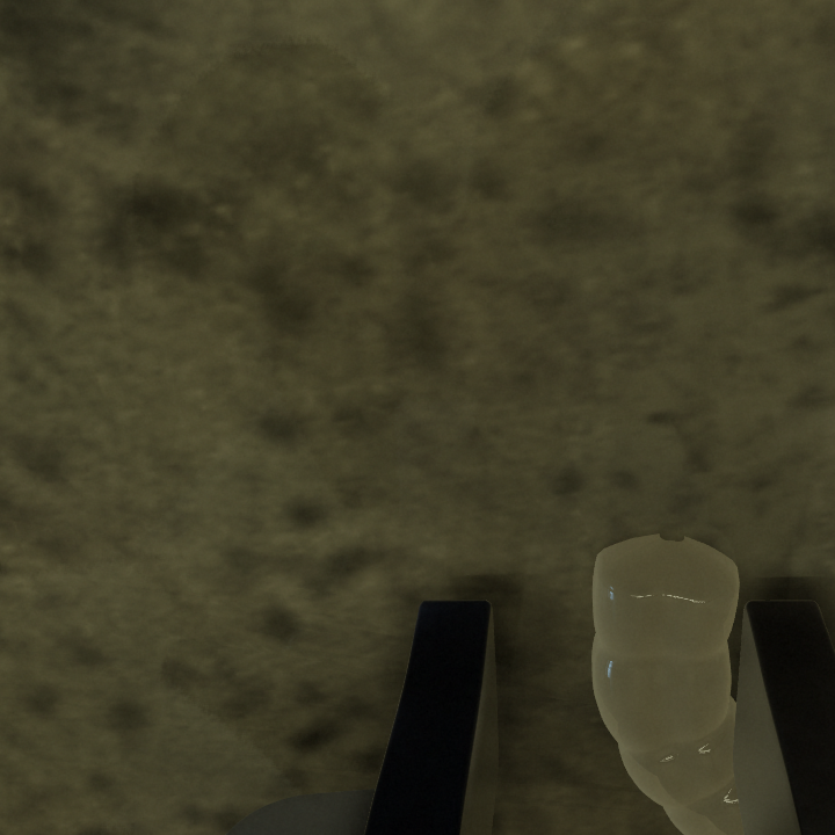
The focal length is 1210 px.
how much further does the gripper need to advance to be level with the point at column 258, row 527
About 0.3 inches.
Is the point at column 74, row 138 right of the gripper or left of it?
Left.
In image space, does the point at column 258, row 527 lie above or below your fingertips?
Above.
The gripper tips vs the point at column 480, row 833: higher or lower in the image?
Higher.
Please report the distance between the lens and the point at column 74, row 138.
About 4.4 inches.
